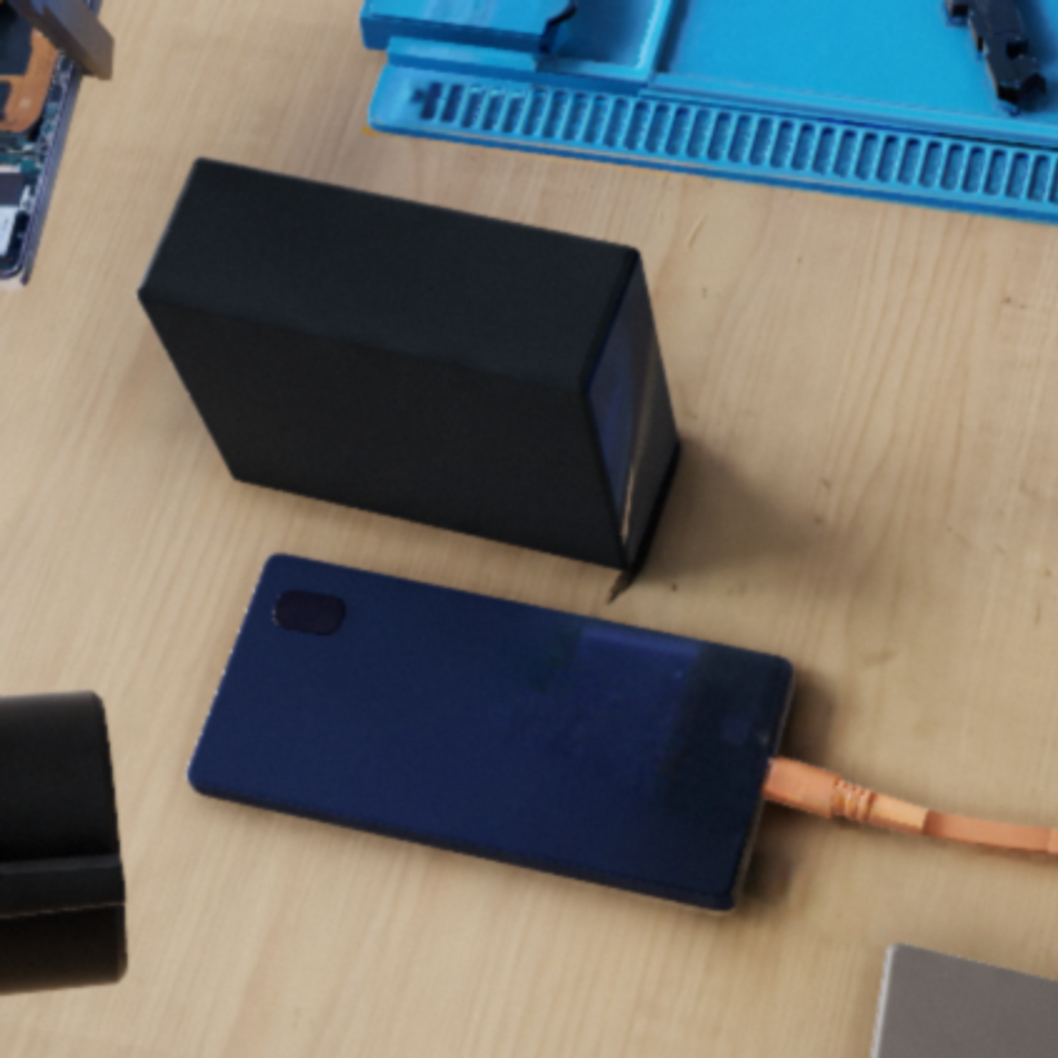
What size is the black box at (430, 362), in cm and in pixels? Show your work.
True size ≈ 14.5 cm
Endpoints: (137, 294), (675, 420)
Size in pixels = √((675 − 137)² + (420 − 294)²) = 553 px
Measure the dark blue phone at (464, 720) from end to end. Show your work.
True size ≈ 15.3 cm
Endpoints: (225, 667), (762, 786)
Size in pixels = √((762 − 225)² + (786 − 667)²) = 550 px
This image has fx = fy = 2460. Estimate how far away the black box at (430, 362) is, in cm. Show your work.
Distance from the camera = focal length × true size ÷ size in pixels = 2460 × 14.5 ÷ 553 = 64.5 cm
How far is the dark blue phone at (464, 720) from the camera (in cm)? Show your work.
Distance from the camera = focal length × true size ÷ size in pixels = 2460 × 15.3 ÷ 550 = 68.4 cm
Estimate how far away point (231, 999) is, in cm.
63.9
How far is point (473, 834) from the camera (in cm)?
64.4
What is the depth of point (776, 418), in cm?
70.1
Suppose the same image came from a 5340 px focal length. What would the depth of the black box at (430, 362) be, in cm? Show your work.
Distance from the camera = focal length × true size ÷ size in pixels = 5340 × 14.5 ÷ 553 = 140.0 cm
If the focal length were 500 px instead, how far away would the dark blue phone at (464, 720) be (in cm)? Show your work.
Distance from the camera = focal length × true size ÷ size in pixels = 500 × 15.3 ÷ 550 = 13.9 cm
